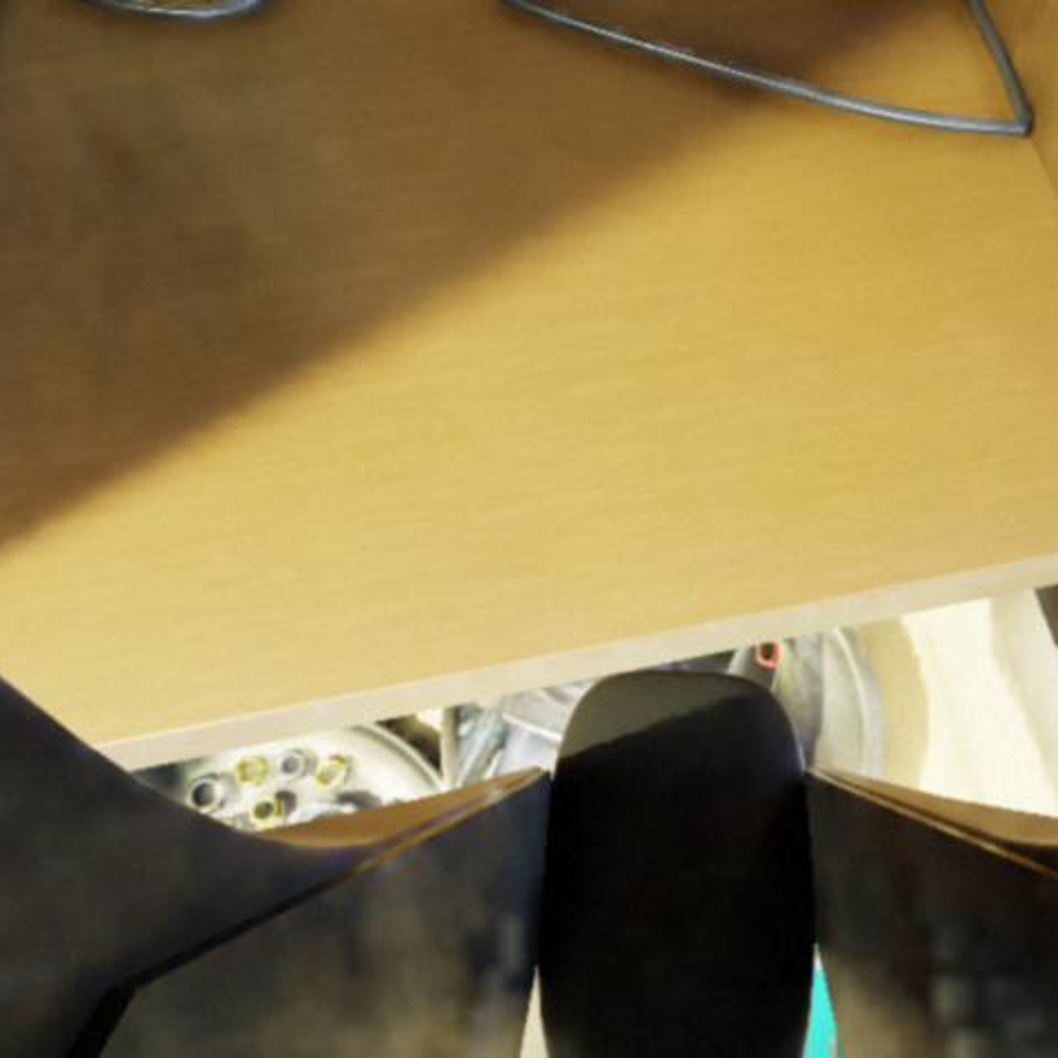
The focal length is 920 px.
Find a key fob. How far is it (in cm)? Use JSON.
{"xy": [638, 973], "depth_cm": 10.0}
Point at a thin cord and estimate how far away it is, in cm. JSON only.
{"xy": [668, 49], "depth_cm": 23.2}
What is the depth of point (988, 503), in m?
0.19
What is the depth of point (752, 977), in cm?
10.0
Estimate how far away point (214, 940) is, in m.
0.04
